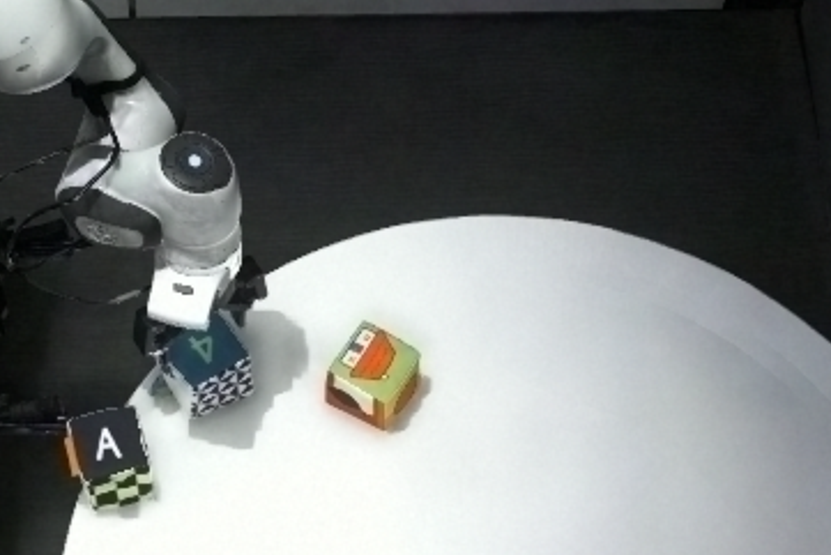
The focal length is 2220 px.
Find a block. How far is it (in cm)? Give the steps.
Pixel: (95, 457)
Opposite edges: (97, 412), (120, 506)
Apparent span = sqrt((120 - 97)^2 + (506 - 412)^2) = 97 px
Physical span ≈ 10.6 cm
Distance = focal length * physical span / apparent span = 2220 * 10.6 / 97 = 242.6 cm
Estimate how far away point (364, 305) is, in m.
2.571
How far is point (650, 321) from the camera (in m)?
2.576
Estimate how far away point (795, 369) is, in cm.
255.2
